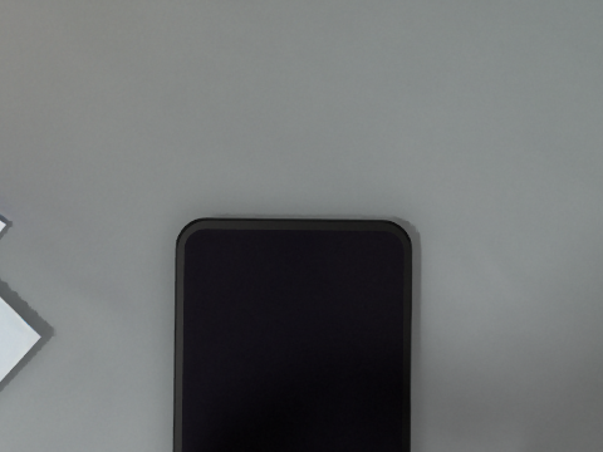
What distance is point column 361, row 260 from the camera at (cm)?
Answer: 25.0
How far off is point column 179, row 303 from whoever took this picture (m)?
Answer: 0.248
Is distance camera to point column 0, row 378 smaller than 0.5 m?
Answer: yep
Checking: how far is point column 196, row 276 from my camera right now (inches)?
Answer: 9.8
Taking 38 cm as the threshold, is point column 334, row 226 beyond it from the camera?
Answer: nope
